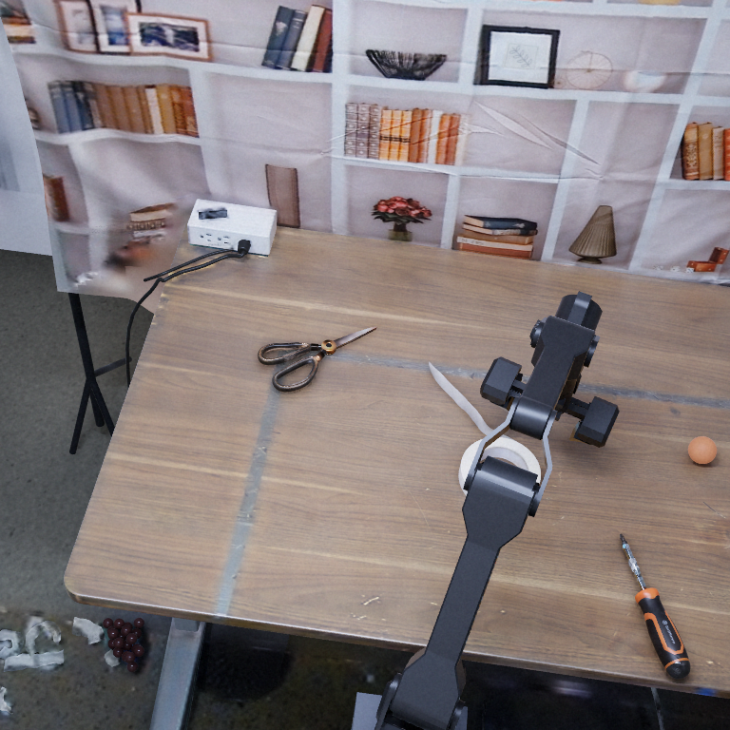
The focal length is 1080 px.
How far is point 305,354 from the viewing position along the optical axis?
5.538ft

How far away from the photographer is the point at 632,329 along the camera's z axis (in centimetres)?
177.5

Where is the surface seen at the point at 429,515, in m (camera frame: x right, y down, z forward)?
(0.091, 0.213, 1.522)

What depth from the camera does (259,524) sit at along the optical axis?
149.4 cm

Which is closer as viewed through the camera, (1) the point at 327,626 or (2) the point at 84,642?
(1) the point at 327,626

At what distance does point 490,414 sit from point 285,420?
0.313 m

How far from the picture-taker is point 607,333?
176.6cm

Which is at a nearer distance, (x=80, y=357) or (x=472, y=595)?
(x=472, y=595)

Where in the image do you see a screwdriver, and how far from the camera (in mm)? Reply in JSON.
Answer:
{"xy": [652, 610], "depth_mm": 1419}

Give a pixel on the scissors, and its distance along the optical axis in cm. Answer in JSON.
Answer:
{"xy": [301, 347], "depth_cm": 169.1}

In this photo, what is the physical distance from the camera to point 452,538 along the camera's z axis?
150.1 centimetres

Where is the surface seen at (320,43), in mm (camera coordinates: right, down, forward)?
(-63, -461, 1543)

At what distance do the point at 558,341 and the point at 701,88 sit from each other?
1.716ft

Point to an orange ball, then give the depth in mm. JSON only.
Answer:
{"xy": [699, 449], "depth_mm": 1584}

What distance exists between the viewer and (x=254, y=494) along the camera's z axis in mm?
1524

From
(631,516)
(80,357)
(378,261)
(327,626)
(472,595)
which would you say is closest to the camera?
(472,595)

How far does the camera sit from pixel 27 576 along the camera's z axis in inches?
93.14

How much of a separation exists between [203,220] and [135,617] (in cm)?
97.0

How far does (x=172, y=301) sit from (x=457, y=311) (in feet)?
1.528

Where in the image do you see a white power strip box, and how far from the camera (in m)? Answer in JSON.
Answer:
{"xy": [240, 225], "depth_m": 1.799}

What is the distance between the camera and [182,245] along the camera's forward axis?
1.826 meters
